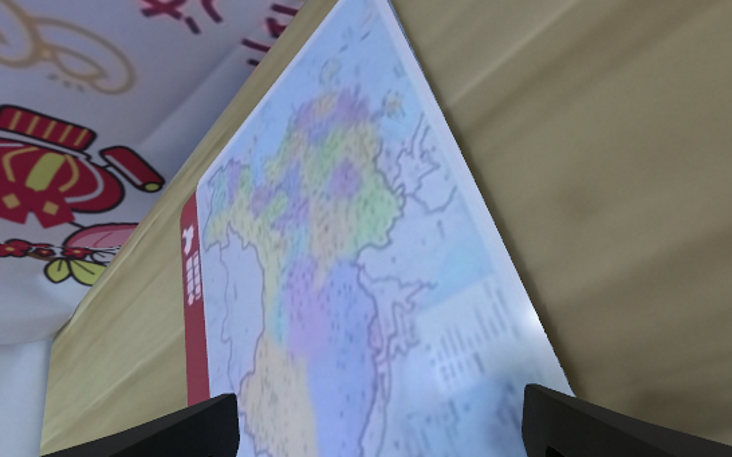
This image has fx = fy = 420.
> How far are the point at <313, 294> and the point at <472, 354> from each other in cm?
9.7cm.
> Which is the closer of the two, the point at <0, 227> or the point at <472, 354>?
The point at <472, 354>.
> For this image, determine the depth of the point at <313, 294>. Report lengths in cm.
21.5cm.
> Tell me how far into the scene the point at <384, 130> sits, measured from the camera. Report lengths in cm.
19.8cm.
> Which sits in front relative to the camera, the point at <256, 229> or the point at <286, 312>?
The point at <286, 312>.
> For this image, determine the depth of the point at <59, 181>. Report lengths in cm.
42.6cm.
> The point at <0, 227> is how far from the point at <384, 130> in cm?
43.5cm.
